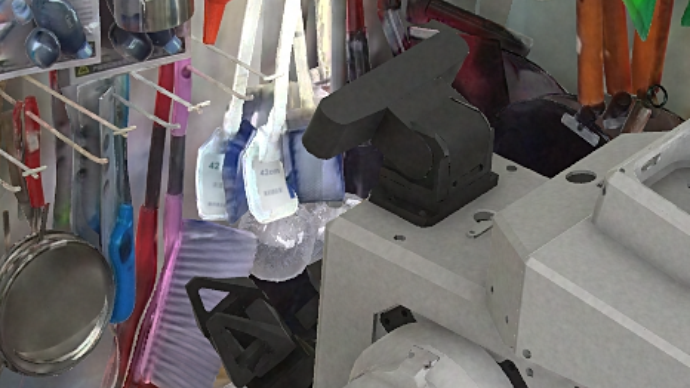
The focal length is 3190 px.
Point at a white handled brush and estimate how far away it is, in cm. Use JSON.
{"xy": [227, 191], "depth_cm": 351.1}
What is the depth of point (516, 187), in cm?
259.1
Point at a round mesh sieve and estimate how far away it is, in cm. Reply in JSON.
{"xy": [48, 292], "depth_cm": 346.8}
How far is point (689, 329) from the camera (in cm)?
230.9
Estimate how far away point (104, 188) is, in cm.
343.9
